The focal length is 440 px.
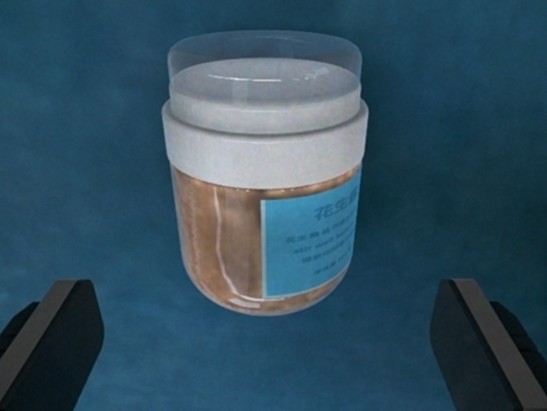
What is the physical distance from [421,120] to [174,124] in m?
0.115

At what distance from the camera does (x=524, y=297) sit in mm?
245

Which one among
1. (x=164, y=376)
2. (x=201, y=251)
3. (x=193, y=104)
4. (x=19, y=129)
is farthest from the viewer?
(x=164, y=376)

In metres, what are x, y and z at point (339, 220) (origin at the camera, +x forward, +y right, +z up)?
(0.151, 0.023, -0.005)

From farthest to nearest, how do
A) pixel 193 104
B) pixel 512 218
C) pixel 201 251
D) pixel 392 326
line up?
pixel 392 326
pixel 512 218
pixel 201 251
pixel 193 104

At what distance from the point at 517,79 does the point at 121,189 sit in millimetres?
187

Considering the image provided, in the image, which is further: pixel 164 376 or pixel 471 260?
pixel 164 376

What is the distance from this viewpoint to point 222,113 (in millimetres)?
127

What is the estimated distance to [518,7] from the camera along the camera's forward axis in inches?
6.82

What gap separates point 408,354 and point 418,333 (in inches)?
0.73

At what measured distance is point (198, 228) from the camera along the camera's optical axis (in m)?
0.150

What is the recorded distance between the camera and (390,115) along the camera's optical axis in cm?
19.5

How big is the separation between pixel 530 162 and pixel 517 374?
157 millimetres

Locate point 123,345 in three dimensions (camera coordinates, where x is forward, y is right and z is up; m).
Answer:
(0.265, -0.090, -0.084)

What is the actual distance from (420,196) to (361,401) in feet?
0.502

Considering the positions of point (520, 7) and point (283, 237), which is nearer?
point (283, 237)

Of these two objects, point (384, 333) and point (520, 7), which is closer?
point (520, 7)

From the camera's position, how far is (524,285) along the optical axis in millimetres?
241

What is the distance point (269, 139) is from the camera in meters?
0.125

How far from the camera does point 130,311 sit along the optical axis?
25.2 cm

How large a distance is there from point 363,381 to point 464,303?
8.13 inches

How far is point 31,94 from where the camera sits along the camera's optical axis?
0.630 feet

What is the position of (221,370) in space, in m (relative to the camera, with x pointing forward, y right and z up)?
(0.276, -0.032, -0.103)
